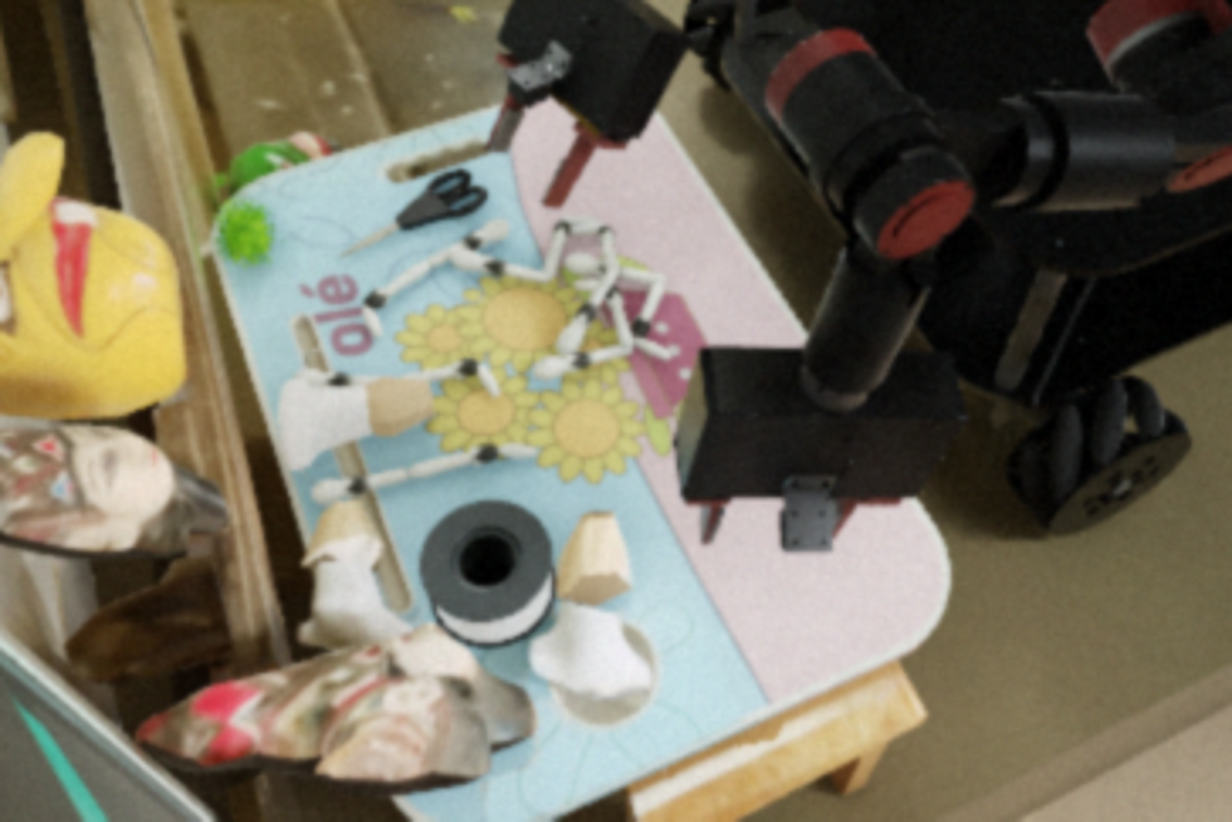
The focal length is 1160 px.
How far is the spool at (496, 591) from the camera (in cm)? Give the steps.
Real span ≈ 9.5 cm
Endpoints: (467, 504), (513, 642)
Span in pixels = √((513 - 467)² + (642 - 504)²) = 145 px
Depth = focal length · real span / span in pixels = 1160 · 9.5 / 145 = 76.0 cm
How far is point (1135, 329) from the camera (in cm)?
103.2
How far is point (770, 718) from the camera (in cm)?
76.6
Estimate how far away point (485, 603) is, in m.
0.735
